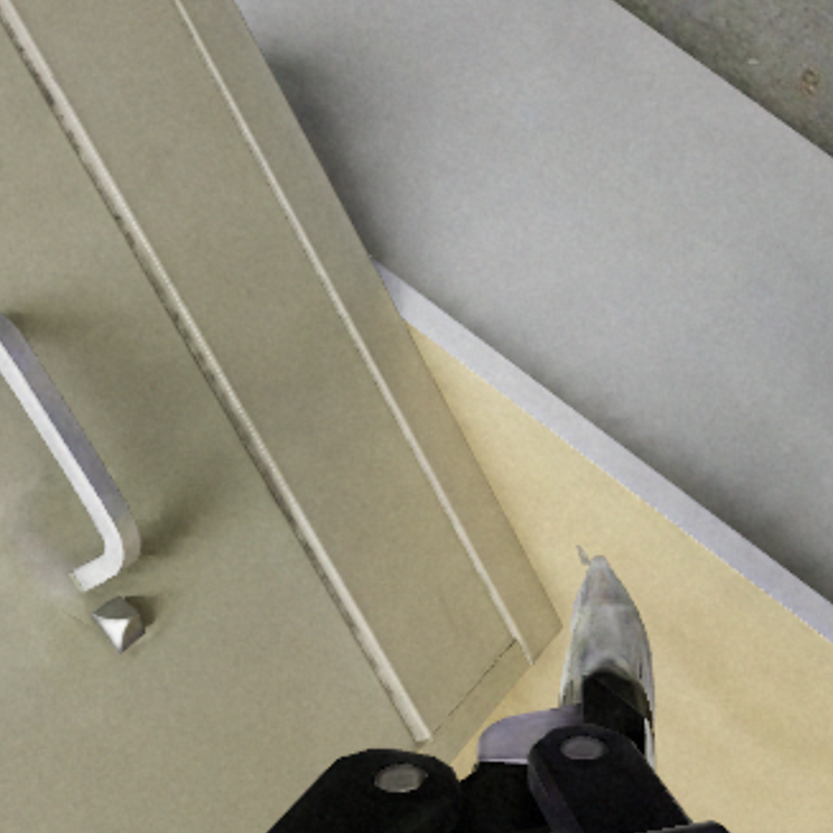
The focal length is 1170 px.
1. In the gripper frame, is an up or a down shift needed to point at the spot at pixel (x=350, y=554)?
down
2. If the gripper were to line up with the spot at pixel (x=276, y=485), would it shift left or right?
left
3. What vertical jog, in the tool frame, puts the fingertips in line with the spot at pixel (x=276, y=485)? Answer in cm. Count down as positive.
6.4
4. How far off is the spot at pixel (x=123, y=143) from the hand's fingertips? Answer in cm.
36.3
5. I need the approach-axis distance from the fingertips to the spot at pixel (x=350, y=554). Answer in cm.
28.6
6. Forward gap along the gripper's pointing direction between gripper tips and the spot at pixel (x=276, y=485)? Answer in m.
0.277
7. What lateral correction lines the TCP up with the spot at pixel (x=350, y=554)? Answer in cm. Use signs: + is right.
-11.9
